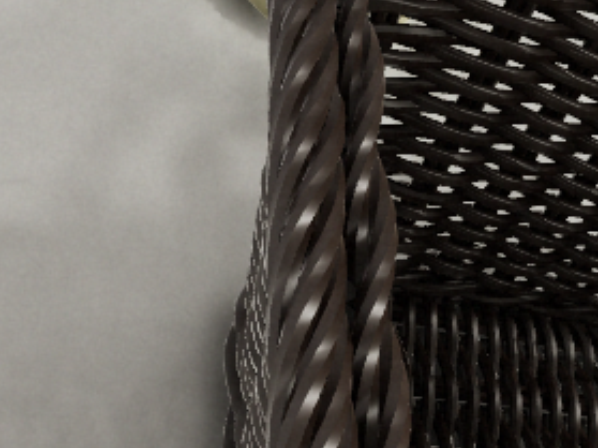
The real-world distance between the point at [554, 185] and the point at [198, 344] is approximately 9 centimeters.
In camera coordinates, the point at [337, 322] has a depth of 10 centimeters.
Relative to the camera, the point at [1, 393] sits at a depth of 19 centimeters.
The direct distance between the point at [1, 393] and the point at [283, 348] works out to 12 centimeters.
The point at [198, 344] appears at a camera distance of 21 centimeters.
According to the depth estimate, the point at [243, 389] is 20 centimeters from the camera.
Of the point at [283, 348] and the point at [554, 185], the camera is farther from the point at [554, 185].
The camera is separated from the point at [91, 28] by 25 centimeters.
